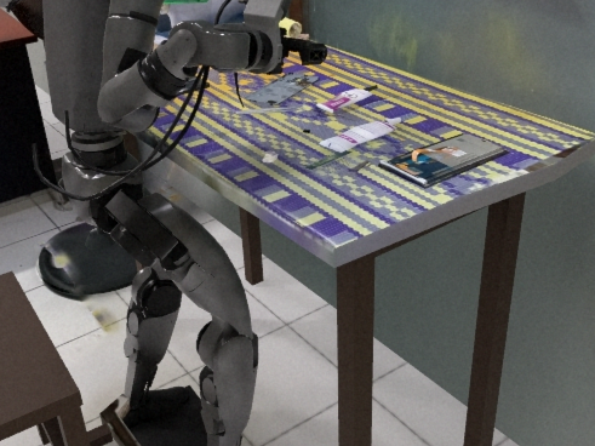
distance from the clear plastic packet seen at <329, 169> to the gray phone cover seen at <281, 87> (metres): 0.364
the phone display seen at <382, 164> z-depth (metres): 1.087
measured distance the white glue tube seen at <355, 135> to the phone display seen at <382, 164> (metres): 0.098
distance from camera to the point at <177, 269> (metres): 1.206
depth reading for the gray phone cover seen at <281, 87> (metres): 1.392
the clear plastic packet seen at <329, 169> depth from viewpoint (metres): 1.085
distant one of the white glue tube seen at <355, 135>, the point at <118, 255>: point at <118, 255>
